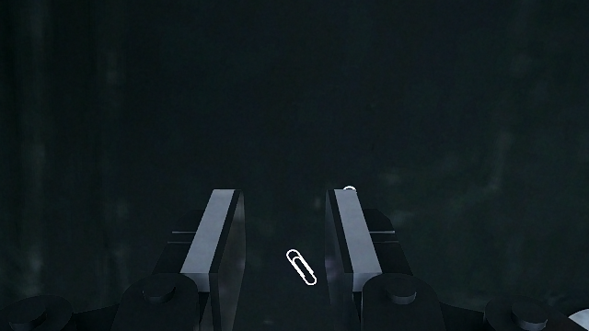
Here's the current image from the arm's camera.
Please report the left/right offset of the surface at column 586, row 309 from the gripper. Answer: 18 cm right
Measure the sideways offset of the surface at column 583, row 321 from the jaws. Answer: 18 cm right
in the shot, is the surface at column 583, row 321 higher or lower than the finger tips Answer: lower
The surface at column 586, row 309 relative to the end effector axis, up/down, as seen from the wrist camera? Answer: 14 cm down
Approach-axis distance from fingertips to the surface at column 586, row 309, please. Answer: 14 cm
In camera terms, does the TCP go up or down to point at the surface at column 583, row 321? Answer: down
